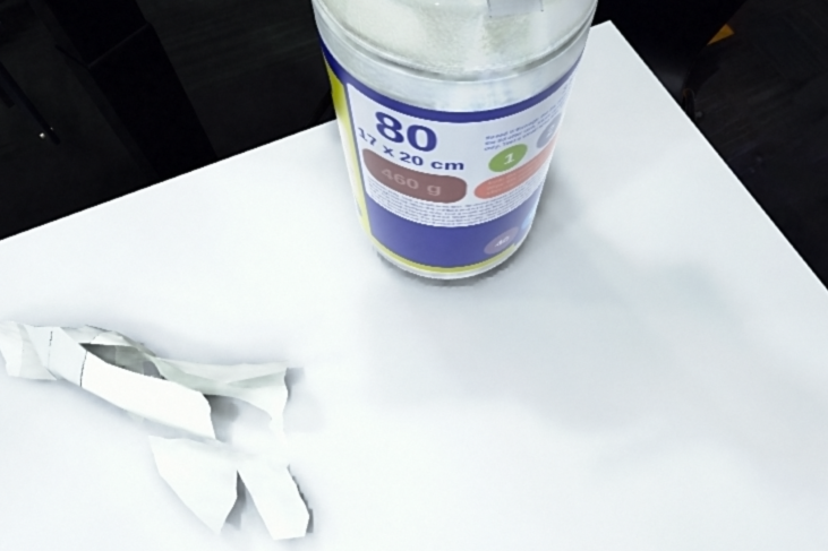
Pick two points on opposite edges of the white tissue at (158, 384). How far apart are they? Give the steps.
True size ≈ 14.7 cm
Opposite edges: (4, 359), (284, 406)
Size in the image = √((284 - 4)² + (406 - 359)²) = 284 px
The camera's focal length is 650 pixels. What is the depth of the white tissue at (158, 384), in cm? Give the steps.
Depth = focal length · true size / size in the image = 650 · 14.7 / 284 = 33.6 cm
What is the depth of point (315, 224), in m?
0.41
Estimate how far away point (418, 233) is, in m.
0.33
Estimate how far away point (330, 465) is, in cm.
34.1
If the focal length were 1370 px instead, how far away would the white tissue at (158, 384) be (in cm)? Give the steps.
Depth = focal length · true size / size in the image = 1370 · 14.7 / 284 = 70.9 cm
